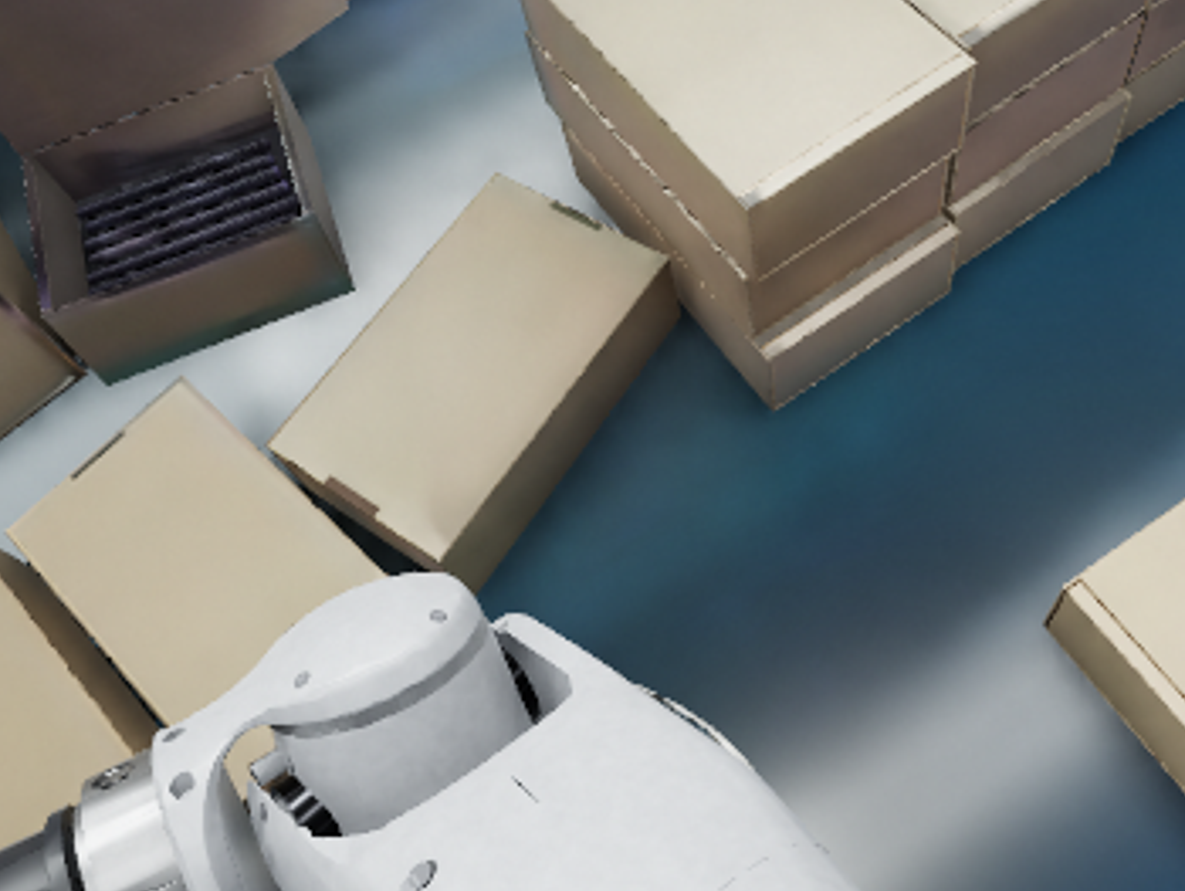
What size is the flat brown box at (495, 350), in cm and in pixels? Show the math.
Physical size ≈ 18.8 cm
Opposite edges: (366, 526), (592, 219)
Size in pixels = √((592 - 366)² + (526 - 219)²) = 381 px
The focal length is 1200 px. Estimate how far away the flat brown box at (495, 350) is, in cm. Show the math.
Depth = focal length · physical size / size in pixels = 1200 · 18.8 / 381 = 59.2 cm
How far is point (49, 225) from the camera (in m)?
0.66
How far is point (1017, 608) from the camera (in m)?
0.55
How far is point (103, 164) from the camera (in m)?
0.70
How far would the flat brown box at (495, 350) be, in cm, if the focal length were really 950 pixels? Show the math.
Depth = focal length · physical size / size in pixels = 950 · 18.8 / 381 = 46.9 cm
